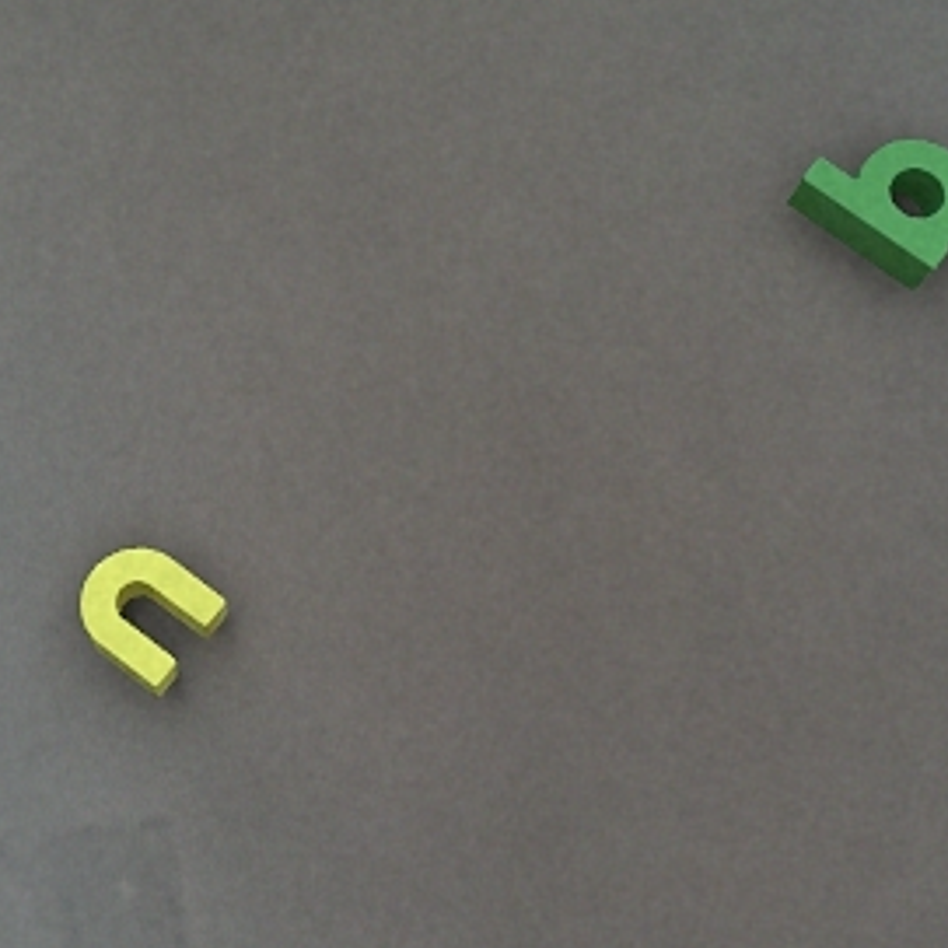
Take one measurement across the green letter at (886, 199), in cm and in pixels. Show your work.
Physical size ~ 2.6 cm
Edges: (853, 247), (926, 143)
Size in the image = sqrt((926 - 853)**2 + (247 - 143)**2) = 127 px
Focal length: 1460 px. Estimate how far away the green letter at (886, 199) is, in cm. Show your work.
Distance = focal length * physical size / size in the image = 1460 * 2.6 / 127 = 29.9 cm
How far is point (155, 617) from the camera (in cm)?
29.6
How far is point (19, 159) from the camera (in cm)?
32.0
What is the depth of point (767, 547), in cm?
30.4
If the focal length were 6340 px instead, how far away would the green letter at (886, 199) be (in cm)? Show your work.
Distance = focal length * physical size / size in the image = 6340 * 2.6 / 127 = 129.8 cm
